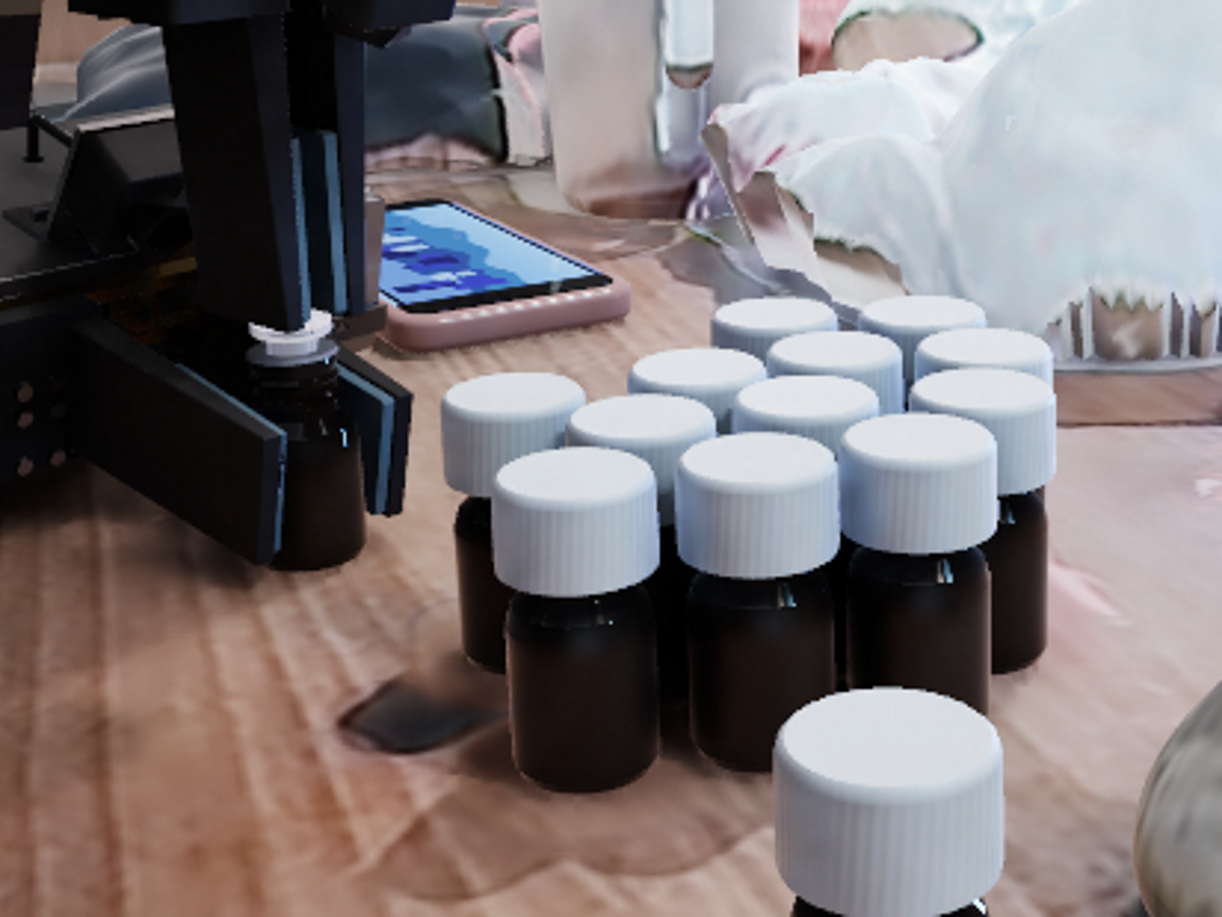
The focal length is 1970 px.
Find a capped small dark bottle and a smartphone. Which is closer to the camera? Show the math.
Capped small dark bottle: at (584, 670), depth ≈ 31.7 cm
Smartphone: at (457, 288), depth ≈ 60.7 cm
Depths: 31.7 < 60.7
Closer to the camera: capped small dark bottle
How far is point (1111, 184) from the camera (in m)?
0.52
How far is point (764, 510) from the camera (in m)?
0.32
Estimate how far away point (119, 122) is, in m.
0.44
